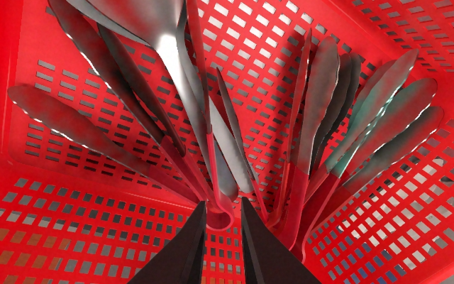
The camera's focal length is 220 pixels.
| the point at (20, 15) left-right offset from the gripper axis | 5.5 in to the left. |
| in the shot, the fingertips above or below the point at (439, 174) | Below. |
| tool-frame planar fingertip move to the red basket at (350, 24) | 4.3 in to the right, 3.6 in up. |
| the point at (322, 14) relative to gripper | 3.2 in to the right, 3.9 in up, 4.6 in forward. |
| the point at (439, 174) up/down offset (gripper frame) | 1.3 in down. |
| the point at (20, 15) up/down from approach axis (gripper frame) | 3.8 in up. |
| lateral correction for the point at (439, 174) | 8.0 in to the right. |
